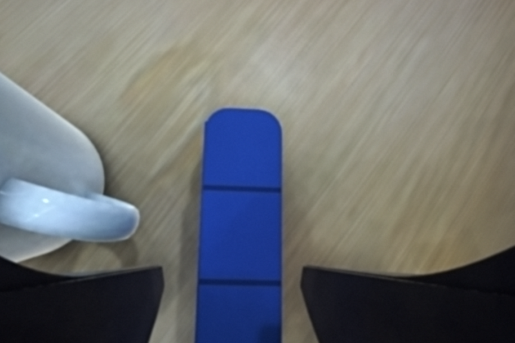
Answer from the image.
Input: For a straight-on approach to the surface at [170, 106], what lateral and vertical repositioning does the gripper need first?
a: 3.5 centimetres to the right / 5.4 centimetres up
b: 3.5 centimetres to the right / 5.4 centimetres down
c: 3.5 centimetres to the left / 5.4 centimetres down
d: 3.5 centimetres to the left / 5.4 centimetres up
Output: d
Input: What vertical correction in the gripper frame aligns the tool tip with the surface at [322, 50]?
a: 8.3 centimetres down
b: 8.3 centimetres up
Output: b
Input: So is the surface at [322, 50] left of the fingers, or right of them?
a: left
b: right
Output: b
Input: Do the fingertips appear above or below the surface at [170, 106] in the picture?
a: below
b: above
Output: a
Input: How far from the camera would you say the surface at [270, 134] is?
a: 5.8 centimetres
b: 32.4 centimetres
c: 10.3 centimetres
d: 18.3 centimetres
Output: c
